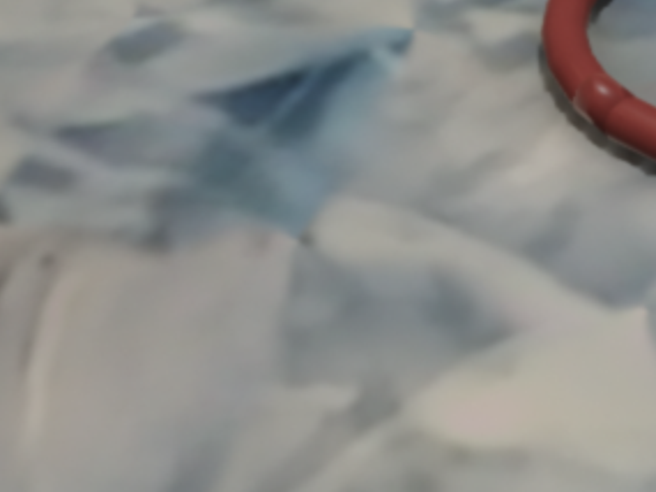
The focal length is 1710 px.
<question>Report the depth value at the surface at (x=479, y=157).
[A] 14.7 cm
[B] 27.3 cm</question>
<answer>B</answer>
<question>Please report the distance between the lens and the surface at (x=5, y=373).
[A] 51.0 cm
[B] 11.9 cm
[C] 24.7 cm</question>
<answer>C</answer>
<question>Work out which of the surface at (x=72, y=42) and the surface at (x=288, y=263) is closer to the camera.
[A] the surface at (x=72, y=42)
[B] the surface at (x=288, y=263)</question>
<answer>B</answer>
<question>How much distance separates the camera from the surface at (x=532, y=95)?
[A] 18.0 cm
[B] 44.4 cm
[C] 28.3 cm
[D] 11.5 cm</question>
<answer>C</answer>
